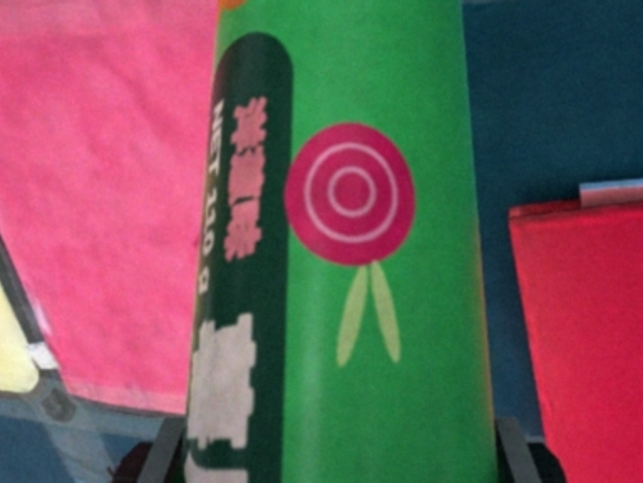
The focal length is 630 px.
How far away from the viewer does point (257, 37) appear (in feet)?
0.453

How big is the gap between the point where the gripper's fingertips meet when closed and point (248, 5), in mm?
103

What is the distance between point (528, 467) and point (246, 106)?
0.093 meters

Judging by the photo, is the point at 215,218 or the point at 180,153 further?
the point at 180,153

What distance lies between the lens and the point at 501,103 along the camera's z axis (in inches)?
10.73

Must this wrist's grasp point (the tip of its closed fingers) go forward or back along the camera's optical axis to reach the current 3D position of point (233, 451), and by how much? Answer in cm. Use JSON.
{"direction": "back", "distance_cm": 3.3}

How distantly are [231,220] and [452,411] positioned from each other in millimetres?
56

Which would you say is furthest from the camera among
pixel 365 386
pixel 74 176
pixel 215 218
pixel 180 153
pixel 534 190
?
pixel 74 176

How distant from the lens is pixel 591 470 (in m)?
0.329

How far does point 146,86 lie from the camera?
324 millimetres

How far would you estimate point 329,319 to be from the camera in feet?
0.366

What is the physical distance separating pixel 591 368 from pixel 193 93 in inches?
9.40

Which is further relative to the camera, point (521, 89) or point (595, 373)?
point (595, 373)

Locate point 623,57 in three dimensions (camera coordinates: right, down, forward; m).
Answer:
(0.122, -0.074, 0.247)

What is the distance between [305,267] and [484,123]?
7.47 inches

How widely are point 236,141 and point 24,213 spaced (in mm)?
316

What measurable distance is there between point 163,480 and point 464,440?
58mm

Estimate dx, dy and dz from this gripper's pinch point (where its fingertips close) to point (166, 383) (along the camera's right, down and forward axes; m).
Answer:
(-0.110, 0.049, 0.291)

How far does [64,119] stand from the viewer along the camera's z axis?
35.3 cm

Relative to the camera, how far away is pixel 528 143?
10.90 inches

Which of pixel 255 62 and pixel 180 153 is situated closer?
pixel 255 62

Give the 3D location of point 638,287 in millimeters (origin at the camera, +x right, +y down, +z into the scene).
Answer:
(142, 21, 274)

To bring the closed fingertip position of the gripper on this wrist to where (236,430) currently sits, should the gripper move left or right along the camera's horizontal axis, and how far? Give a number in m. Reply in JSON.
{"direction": "left", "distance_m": 0.019}

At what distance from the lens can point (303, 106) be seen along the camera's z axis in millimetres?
127

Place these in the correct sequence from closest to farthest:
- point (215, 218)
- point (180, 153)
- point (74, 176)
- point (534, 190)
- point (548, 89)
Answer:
point (215, 218) < point (548, 89) < point (534, 190) < point (180, 153) < point (74, 176)

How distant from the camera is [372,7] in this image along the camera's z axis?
13.4 cm

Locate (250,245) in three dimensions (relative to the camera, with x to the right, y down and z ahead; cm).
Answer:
(-1.4, 0.1, 12.2)
